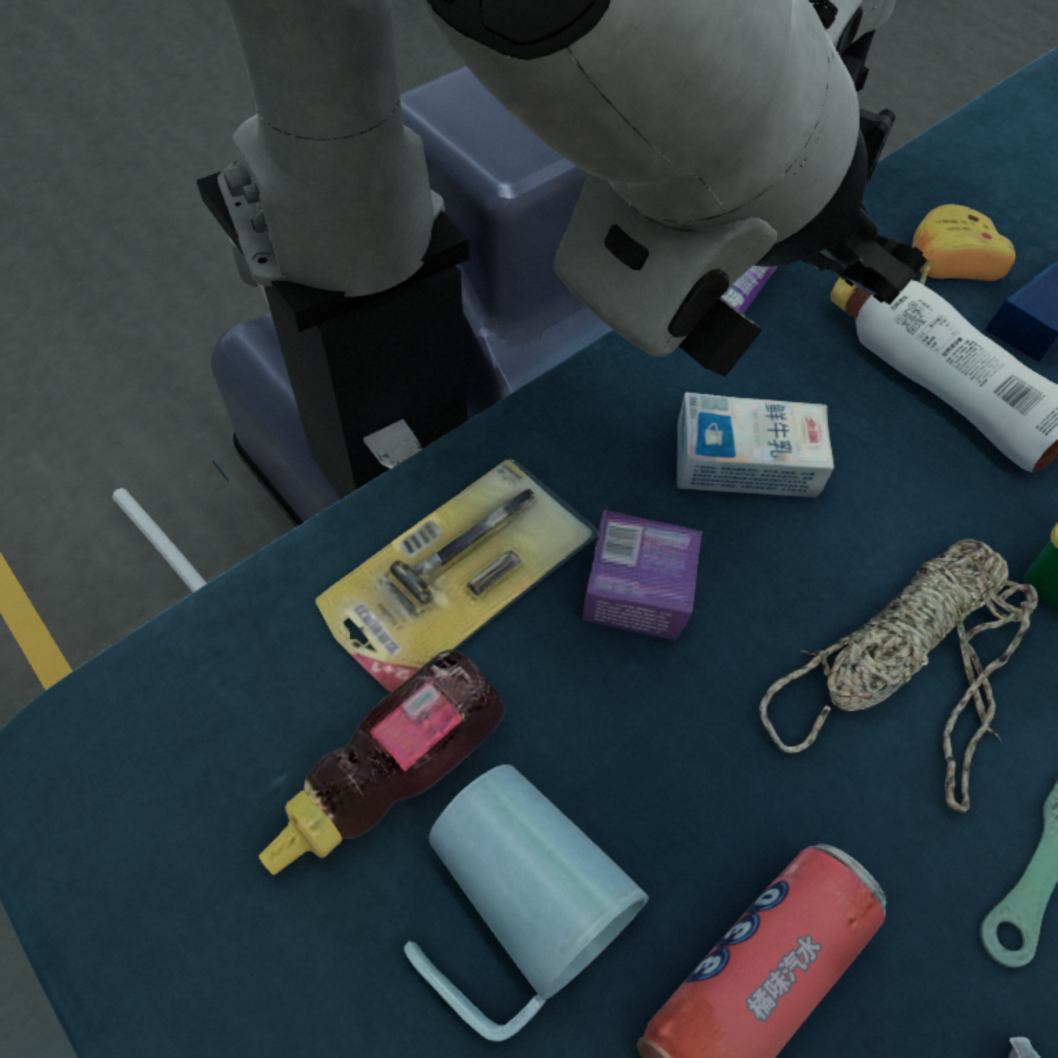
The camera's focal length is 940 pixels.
> Tell me the width of the brown squeeze bottle at x=444, y=730 in the real world. Use a full sentence.
For the brown squeeze bottle at x=444, y=730, the width is 59 mm.
> The small purple box at x=637, y=591 width? Use a full sentence.
The breadth of the small purple box at x=637, y=591 is about 70 mm.
> please estimate depth for the light blue mug
Use a full sentence.
The light blue mug has a depth from the camera of 503 mm.
> Which of these is closer to the viewer: the small purple box at x=637, y=591 or the red drink can? Use a full sentence.
Weighing the small purple box at x=637, y=591 against the red drink can for camera distance, the nearer is the red drink can.
> Compare the brown squeeze bottle at x=444, y=730 with the white bottle at x=918, y=321: which one is closer to the camera? Use a full sentence.
Of the brown squeeze bottle at x=444, y=730 and the white bottle at x=918, y=321, nearest the camera position is the brown squeeze bottle.
